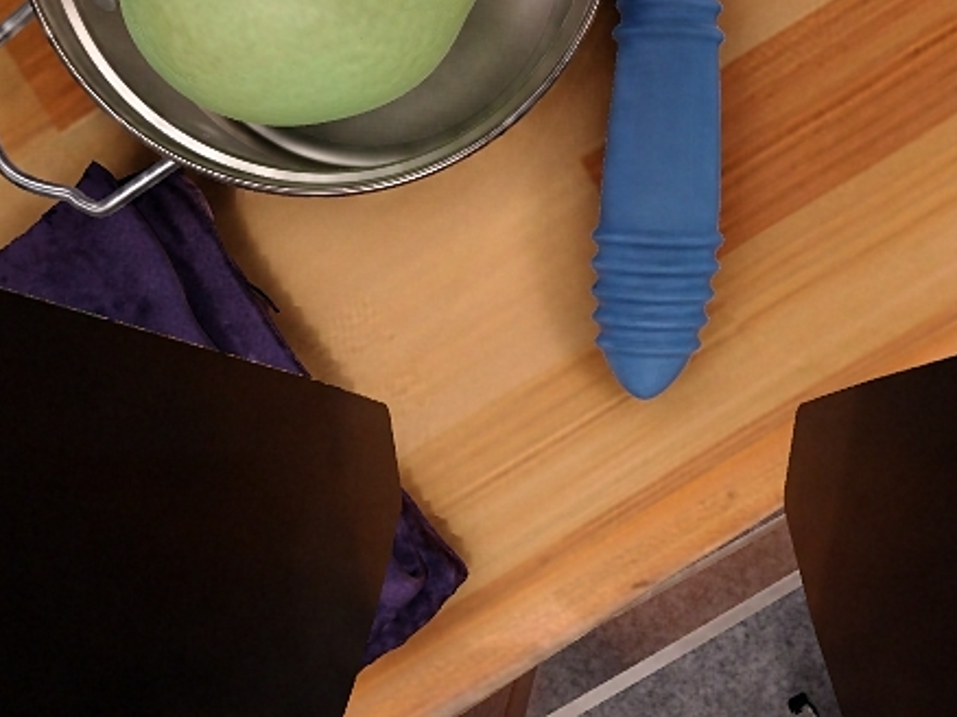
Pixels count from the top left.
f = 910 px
Prompt: Please report the left/right offset of the spot at (147, 322) from the gripper. Give it in centimeters. Spell it out.
Response: Eight centimetres to the left

Prompt: Robot, how far forward along the gripper's pointing direction is the spot at (344, 127) from your fingertips (centimeters)? Spell it out.
Response: Eleven centimetres

Prompt: Current distance from fingertips to the blue handled spoon located at (658, 289) (centimeters)? Spell it out.
Response: Nine centimetres

Prompt: Is the spot at (420, 318) at a distance of less than 16 centimetres from the tips of the gripper fingers? Return a boolean.
Response: True

Prompt: left shift needed to align gripper with the spot at (344, 127)? Return a boolean.
Response: True

Prompt: How far forward, along the gripper's axis, is the spot at (147, 322) from the tips of the jaws (centimeters)? Spell it out.
Response: Eight centimetres

